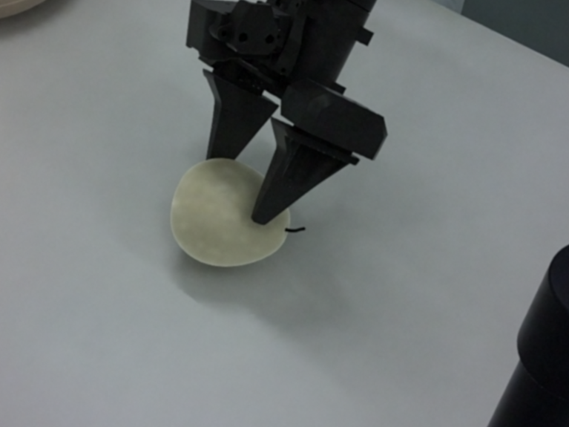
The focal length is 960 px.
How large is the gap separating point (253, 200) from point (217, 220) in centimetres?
2.8

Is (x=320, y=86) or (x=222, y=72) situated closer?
(x=320, y=86)

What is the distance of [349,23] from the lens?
63.3 cm

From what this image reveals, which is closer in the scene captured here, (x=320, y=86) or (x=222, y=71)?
(x=320, y=86)

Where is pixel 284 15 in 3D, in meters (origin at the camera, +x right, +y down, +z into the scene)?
(0.000, -0.127, 0.620)

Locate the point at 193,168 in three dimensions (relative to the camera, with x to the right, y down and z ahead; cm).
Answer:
(-6.3, -3.2, 66.8)

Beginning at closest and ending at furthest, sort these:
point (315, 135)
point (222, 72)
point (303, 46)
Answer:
point (315, 135) → point (303, 46) → point (222, 72)

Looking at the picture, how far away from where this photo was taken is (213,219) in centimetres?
64.4

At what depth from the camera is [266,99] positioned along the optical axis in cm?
72.2

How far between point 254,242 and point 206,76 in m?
0.138

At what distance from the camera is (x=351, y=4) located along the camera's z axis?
24.73 inches

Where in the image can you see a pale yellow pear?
(201, 210)

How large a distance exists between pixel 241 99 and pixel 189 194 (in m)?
0.097

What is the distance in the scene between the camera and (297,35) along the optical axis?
62.1 centimetres

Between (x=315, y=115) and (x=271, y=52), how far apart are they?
0.075 meters

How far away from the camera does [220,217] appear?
0.643 metres

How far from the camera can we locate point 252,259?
2.184ft

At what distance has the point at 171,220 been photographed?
26.24 inches
